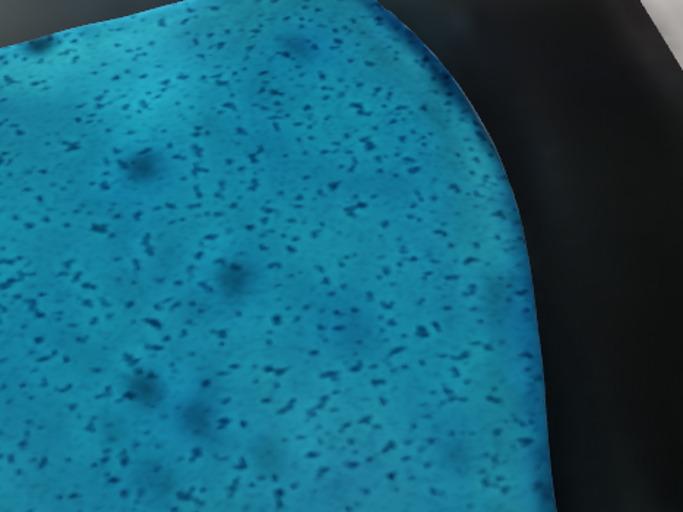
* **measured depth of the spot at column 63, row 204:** 13.0cm
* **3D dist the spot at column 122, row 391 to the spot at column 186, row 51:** 4.2cm
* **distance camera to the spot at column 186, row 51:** 14.3cm
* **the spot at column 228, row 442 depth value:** 11.6cm
